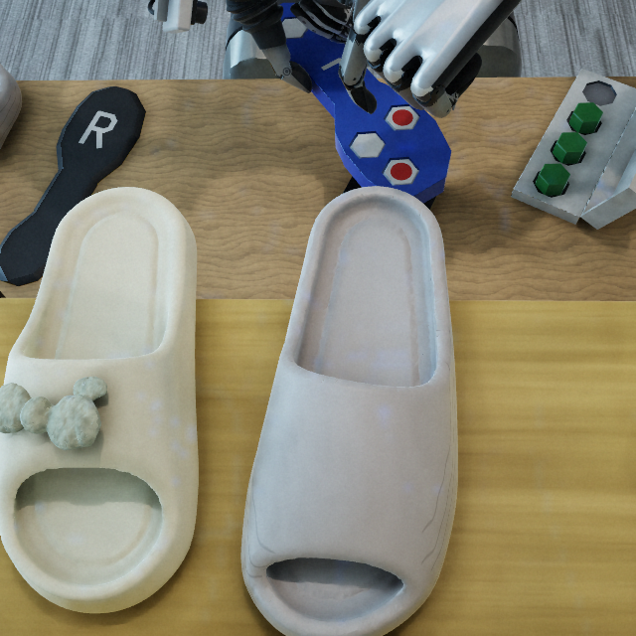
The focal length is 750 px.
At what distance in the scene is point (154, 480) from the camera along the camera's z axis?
37.1cm

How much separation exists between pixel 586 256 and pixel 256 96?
315 mm

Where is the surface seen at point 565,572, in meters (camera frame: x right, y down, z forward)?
(0.130, 0.134, 0.392)

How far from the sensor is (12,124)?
2.139 feet

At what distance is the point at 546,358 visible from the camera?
0.447 metres

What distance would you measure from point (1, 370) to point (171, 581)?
0.169m

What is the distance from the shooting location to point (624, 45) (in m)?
1.718

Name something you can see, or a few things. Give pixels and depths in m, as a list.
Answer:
- greyish-pink slipper (381, 455): 0.354 m
- cream slipper (105, 406): 0.362 m
- marked plug (405, 114): 0.535 m

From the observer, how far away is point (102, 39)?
1779 millimetres

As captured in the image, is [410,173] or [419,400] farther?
[410,173]

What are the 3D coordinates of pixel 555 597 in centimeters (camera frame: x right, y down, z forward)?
(12.3, 14.5, 38.6)

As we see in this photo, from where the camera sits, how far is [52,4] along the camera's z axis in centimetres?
183.9

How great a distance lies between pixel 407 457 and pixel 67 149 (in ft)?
1.433

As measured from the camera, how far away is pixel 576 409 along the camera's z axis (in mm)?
432

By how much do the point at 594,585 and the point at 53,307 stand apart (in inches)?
13.34

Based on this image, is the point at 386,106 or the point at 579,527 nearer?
the point at 579,527

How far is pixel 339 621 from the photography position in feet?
1.176

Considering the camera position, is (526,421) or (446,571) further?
(526,421)
